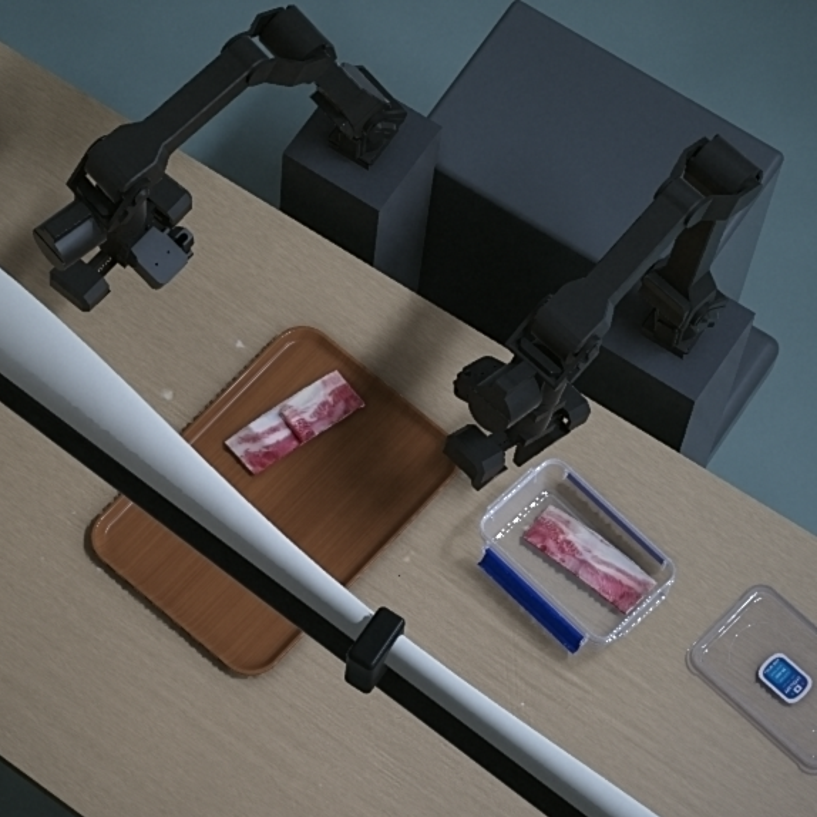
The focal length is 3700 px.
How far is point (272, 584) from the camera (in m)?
2.845
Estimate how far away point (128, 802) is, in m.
4.130
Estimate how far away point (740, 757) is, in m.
4.168
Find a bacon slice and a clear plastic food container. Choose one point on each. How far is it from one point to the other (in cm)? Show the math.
Bacon slice: pixel (602, 567), depth ≈ 424.1 cm
Clear plastic food container: pixel (568, 604), depth ≈ 423.6 cm
Gap across the image ≈ 5.8 cm
Depth gap = 424.1 - 423.6 = 0.5 cm
Straight-line distance = √(gap across the image² + depth gap²) = √(5.8² + 0.5²) = 5.8 cm
